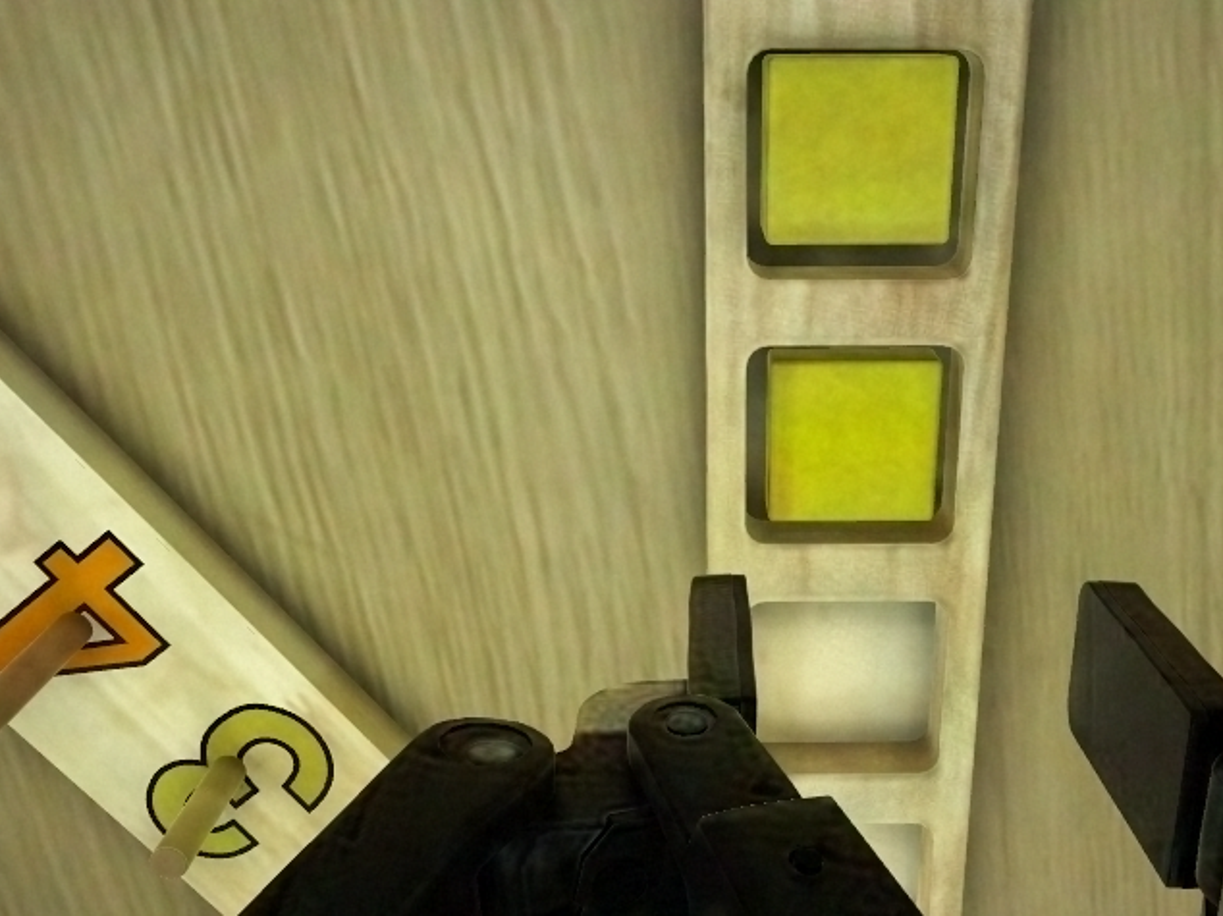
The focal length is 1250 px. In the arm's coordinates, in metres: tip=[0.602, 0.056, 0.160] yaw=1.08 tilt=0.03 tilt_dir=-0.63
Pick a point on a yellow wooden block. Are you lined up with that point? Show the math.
Yellow wooden block: at (867, 149)
Where the gripper would land: (845, 469)
Gap right in the image: about 0.000 m
Gap up in the image: about 0.059 m
Image right, in the arm's axes = (cos(yaw), sin(yaw)) = (cos(1.08), sin(1.08)) = (0.471, 0.882)
Image up, in the arm's axes = (-sin(yaw), cos(yaw)) = (-0.882, 0.471)
Move = gap right * image right + gap up * image up = 0.000 * (0.471, 0.882) + 0.059 * (-0.882, 0.471) = (-0.052, 0.028) m
New position = tip + move = (0.602, 0.056) + (-0.052, 0.028) = (0.550, 0.084) m
Length of the move = sqrt((-0.052)^2 + 0.028^2) = 0.059 m
Lined up (within 0.02 m)? 0.059 >= 0.02, so no
